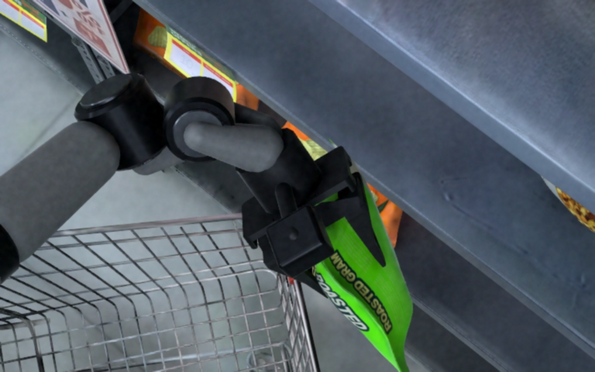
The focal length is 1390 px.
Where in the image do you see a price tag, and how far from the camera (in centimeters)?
(37, 27), 196.7 centimeters

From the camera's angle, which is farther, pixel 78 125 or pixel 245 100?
pixel 245 100

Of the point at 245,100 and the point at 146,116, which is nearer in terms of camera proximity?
the point at 146,116

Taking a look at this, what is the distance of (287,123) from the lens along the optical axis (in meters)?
1.732

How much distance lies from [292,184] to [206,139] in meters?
0.085

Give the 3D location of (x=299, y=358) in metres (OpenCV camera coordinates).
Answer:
(0.002, 0.198, 1.597)

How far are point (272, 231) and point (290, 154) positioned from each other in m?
0.073

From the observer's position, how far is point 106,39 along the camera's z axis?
1.731 m

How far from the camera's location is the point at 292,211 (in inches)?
42.84

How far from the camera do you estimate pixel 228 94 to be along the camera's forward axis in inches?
44.45

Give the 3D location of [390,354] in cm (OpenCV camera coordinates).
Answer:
(7.8, 14.2, 116.8)

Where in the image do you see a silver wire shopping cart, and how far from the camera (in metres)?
[268, 361], 2.113 metres

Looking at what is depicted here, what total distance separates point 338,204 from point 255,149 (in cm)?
8.5

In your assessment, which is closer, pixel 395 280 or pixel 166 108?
pixel 166 108

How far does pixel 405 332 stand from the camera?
1206 millimetres

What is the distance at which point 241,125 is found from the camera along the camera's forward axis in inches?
43.49

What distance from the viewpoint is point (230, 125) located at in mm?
1098

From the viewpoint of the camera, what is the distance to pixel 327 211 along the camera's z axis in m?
1.131

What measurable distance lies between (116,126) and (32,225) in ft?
0.359
